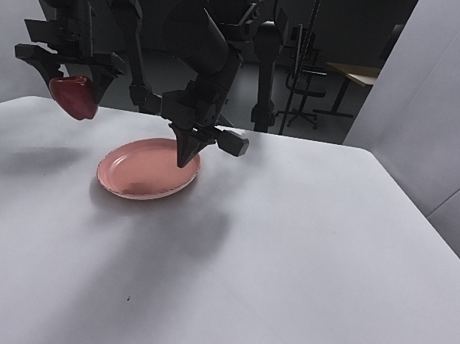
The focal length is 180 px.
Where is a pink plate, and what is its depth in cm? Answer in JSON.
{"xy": [155, 170], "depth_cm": 39.7}
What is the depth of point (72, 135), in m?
0.488
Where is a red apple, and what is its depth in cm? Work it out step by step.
Pixel: (75, 91)
Edges: (71, 76), (76, 119)
Apparent size = sqrt((76 - 71)^2 + (119 - 76)^2) = 43 px
Real size: about 8.8 cm
Distance = focal length * real size / apparent size = 180 * 8.8 / 43 = 36.8 cm
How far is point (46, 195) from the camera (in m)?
0.324
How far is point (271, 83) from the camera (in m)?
0.574
